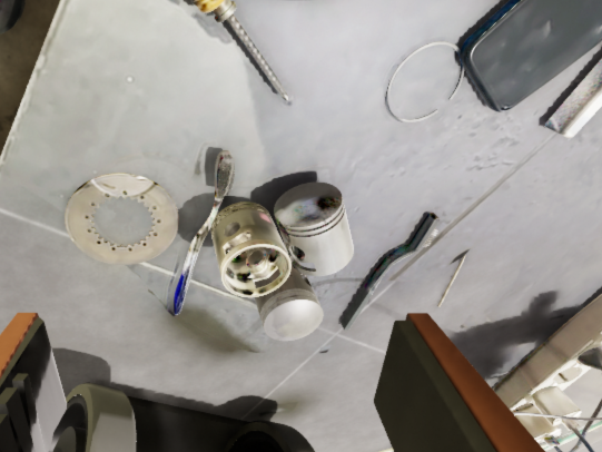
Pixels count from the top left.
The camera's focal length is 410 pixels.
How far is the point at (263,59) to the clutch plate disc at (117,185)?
~14.8 centimeters
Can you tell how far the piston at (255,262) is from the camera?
~36.4 centimeters
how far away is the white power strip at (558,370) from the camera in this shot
~65.2 centimeters
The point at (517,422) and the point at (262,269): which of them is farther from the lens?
the point at (262,269)
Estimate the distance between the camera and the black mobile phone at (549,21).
~34.2 centimeters
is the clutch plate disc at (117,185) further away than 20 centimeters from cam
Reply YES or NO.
YES
